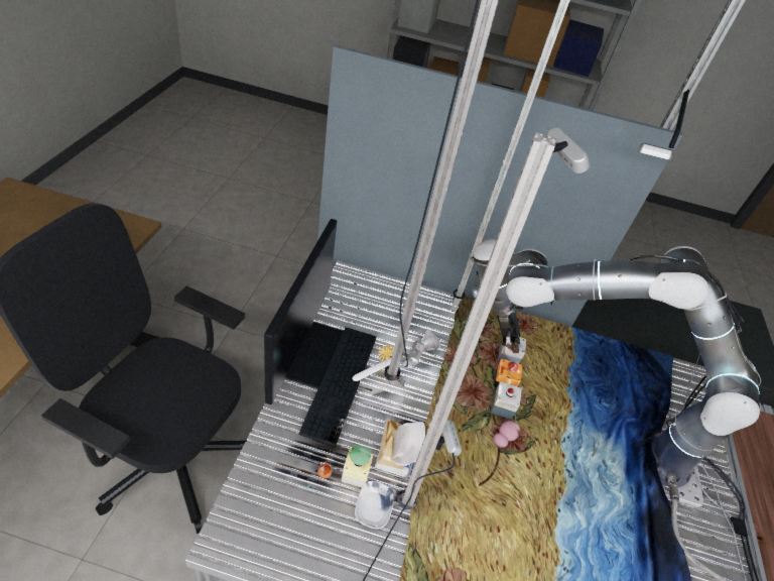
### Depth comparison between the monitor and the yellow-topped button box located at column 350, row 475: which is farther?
monitor

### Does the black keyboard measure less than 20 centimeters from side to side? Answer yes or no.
yes

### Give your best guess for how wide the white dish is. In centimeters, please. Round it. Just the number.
10

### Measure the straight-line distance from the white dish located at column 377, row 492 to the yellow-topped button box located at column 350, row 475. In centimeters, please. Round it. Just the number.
10

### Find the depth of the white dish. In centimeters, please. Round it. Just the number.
155

